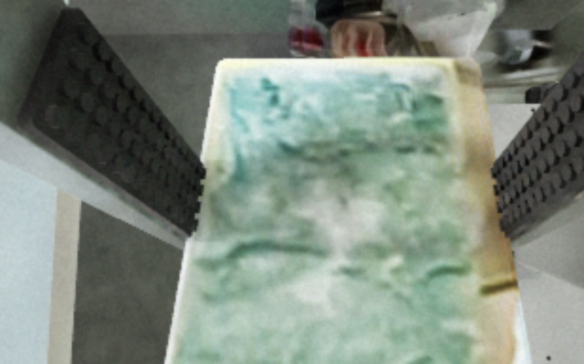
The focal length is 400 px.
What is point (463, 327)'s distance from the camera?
0.091 meters

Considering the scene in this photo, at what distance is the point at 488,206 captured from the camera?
100mm

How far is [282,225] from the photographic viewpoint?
0.106 meters

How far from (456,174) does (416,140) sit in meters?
0.014

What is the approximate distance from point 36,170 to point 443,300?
0.277 ft

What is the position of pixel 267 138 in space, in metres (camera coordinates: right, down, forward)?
(-0.005, -0.013, 0.116)

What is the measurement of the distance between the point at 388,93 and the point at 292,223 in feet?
0.157

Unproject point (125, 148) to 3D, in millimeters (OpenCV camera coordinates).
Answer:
(-28, -7, 77)

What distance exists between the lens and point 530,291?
80.5cm

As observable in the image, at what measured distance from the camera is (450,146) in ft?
0.352

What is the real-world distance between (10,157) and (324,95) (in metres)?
0.078

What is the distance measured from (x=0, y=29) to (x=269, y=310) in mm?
74

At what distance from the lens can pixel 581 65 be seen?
0.195 feet

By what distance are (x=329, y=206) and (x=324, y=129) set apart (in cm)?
2.3

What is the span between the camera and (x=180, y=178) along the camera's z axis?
101mm

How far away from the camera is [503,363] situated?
87 millimetres

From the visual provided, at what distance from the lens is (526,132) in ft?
0.265

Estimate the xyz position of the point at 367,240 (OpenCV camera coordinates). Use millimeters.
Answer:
(20, 14, 102)
